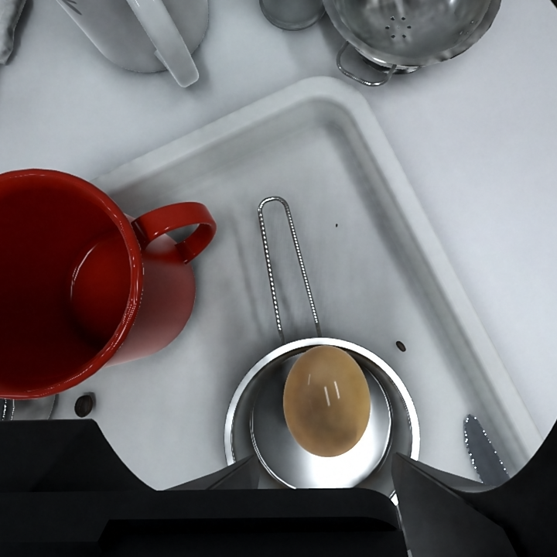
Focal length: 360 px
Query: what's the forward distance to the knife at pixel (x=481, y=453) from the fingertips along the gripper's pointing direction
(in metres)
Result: Approximately 0.042 metres
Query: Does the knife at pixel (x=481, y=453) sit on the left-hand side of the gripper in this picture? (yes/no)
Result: No
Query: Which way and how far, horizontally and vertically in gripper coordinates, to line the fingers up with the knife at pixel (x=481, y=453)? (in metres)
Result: Right by 0.091 metres, down by 0.045 metres
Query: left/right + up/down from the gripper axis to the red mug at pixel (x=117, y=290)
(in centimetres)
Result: Left by 12.5 centimetres, up by 3.5 centimetres
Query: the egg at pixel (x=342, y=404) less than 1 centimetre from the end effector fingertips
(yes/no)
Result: No
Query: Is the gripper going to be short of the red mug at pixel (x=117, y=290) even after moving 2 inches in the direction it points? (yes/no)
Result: Yes
